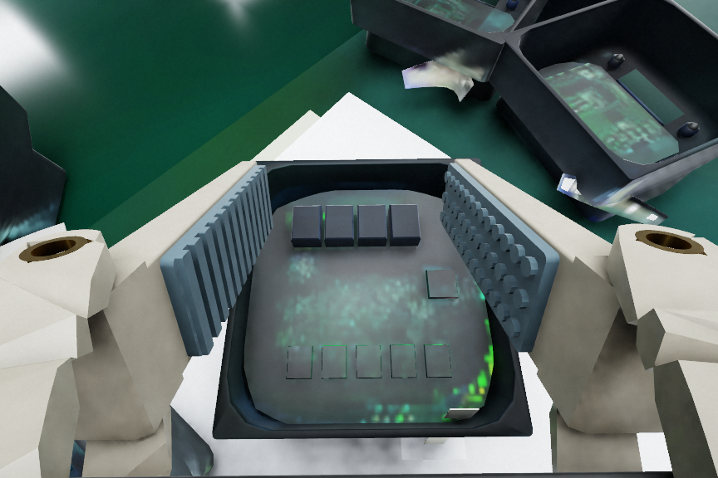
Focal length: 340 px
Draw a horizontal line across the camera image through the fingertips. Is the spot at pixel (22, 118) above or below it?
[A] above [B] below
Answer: A
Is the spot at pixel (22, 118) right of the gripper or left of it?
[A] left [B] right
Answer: A
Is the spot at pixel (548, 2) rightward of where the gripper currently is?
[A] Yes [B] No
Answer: A
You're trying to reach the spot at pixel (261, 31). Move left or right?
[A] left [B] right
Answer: A
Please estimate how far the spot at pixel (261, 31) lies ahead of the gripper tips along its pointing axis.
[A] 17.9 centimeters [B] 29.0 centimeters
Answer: A
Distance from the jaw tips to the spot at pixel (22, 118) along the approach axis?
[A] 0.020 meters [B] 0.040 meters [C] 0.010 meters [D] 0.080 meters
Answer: D
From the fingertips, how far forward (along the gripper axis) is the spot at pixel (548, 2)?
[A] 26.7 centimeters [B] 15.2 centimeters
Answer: B
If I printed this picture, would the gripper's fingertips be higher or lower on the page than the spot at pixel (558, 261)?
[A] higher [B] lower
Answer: A
